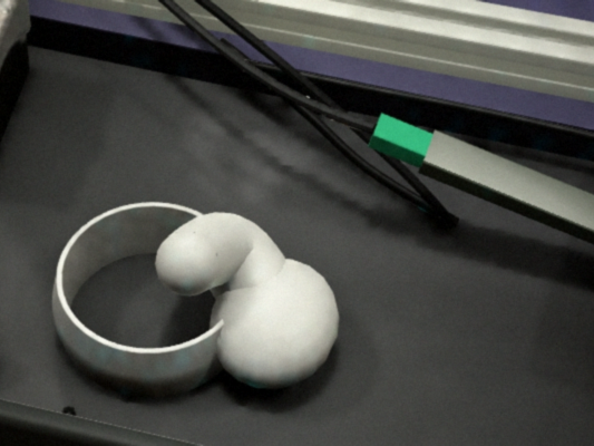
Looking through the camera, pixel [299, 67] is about 38.3in away.
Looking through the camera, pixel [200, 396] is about 35.0in away.
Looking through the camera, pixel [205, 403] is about 34.9in away.
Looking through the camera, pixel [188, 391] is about 35.0in away.
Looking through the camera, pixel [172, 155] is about 38.0in away.
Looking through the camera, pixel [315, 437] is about 34.6in away.
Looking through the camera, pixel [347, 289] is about 36.4in away.
